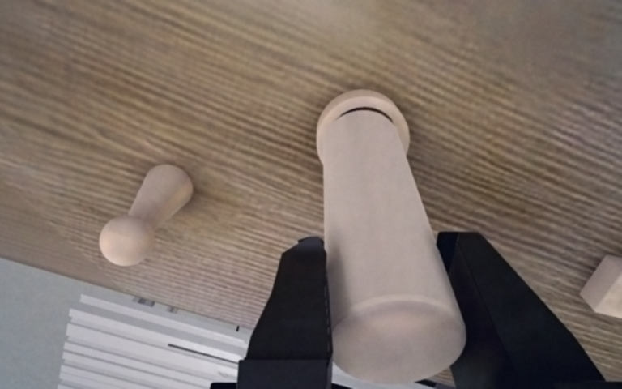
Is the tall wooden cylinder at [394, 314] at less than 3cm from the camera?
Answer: no
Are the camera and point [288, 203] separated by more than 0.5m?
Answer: no
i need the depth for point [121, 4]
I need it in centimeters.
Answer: 17.2cm
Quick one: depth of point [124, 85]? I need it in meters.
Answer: 0.186m
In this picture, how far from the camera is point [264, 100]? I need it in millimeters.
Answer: 188mm
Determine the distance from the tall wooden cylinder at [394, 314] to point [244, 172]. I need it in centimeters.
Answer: 13.8cm
